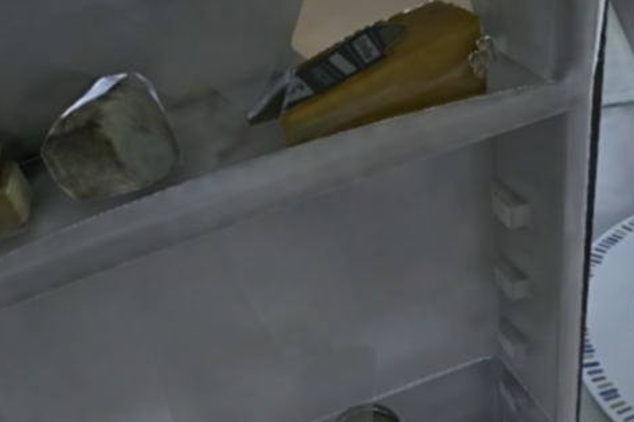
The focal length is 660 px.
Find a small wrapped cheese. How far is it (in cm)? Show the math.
Location: (102, 152)
Edges: (49, 169), (165, 111)
Size in the image = sqrt((165 - 49)^2 + (169 - 111)^2) = 130 px
Physical size ≈ 6.1 cm
Depth = focal length * physical size / size in the image = 660 * 6.1 / 130 = 31.0 cm
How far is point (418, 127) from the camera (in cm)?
28.5
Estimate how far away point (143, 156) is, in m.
0.294
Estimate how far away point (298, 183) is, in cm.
28.8
